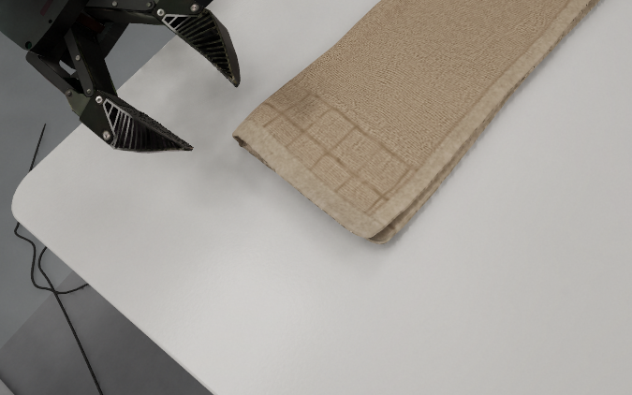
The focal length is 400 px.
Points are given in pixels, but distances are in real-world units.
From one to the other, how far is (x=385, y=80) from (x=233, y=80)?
127 millimetres

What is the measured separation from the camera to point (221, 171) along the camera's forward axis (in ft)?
1.099

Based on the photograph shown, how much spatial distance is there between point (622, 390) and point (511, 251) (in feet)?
0.282

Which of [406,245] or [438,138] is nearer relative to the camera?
[406,245]

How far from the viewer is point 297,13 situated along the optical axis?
16.47 inches

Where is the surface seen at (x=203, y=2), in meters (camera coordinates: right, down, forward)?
(-0.287, -0.505, 1.012)

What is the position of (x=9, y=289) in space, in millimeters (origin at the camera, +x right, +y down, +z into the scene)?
(-977, 291, 1347)

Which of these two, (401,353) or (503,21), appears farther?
(503,21)

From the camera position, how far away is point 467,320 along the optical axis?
0.761ft

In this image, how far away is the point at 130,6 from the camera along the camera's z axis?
0.276 m

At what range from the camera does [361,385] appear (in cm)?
23.1

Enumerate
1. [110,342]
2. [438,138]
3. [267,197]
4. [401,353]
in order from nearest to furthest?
[401,353], [438,138], [267,197], [110,342]

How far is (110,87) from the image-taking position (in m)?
0.302

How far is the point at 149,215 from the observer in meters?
0.331

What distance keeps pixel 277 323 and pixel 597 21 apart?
353mm

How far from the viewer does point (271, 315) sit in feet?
0.866

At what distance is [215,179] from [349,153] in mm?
116
